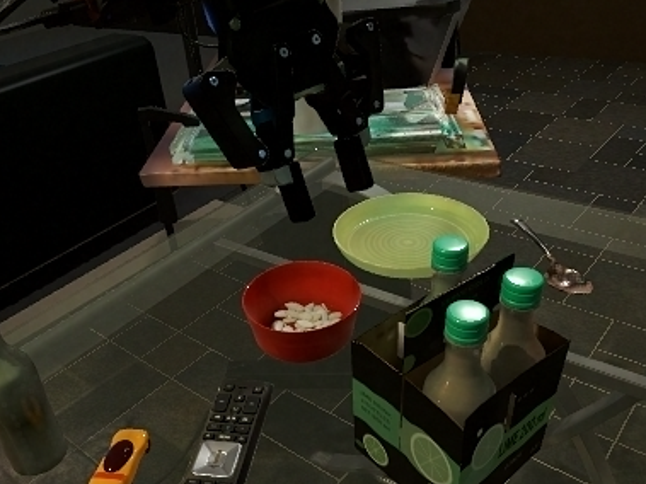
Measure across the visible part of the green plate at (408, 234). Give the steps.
True size ≈ 18.6 cm
Opposite edges: (334, 235), (488, 235)
Size in the image = 488 - 334 = 154 px
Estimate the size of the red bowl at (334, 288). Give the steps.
True size ≈ 11.7 cm
Opposite edges: (243, 311), (357, 311)
Size in the image = 357 - 243 = 114 px
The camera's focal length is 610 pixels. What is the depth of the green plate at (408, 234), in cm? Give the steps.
Depth = focal length * true size / size in the image = 610 * 18.6 / 154 = 73.7 cm
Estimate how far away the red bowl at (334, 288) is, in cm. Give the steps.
Depth = focal length * true size / size in the image = 610 * 11.7 / 114 = 62.6 cm
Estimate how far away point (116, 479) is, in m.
0.48
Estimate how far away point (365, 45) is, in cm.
39.5
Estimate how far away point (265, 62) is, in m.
0.36
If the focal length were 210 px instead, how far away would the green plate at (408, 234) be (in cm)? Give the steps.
Depth = focal length * true size / size in the image = 210 * 18.6 / 154 = 25.4 cm
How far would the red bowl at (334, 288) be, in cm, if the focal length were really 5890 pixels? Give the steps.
Depth = focal length * true size / size in the image = 5890 * 11.7 / 114 = 604.5 cm
